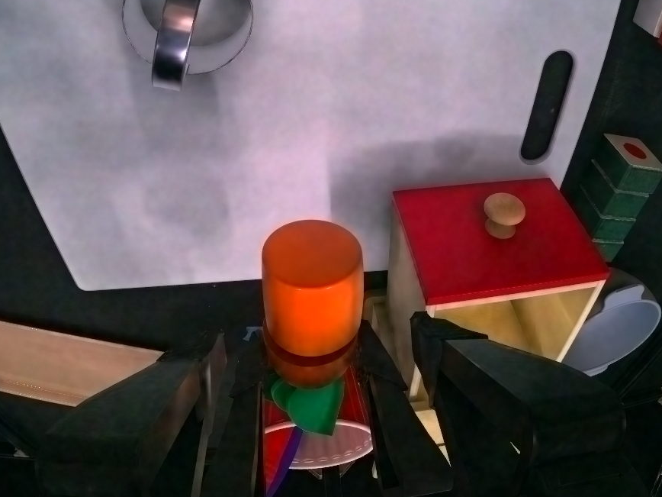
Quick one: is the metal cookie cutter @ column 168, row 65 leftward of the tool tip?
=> yes
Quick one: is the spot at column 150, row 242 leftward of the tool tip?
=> yes
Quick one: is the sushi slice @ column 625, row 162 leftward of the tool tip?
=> no
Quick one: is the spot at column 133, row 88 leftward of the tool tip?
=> yes
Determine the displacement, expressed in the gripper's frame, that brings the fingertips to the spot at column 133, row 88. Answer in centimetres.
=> left by 9 centimetres, then up by 6 centimetres, then forward by 13 centimetres
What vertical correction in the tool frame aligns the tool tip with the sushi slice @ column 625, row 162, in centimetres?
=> up by 3 centimetres
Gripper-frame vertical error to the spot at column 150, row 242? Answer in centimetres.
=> down by 5 centimetres
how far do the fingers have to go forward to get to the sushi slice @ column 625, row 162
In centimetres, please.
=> 13 centimetres
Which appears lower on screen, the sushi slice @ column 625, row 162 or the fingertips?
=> the fingertips
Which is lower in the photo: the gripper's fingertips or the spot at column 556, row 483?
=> the spot at column 556, row 483
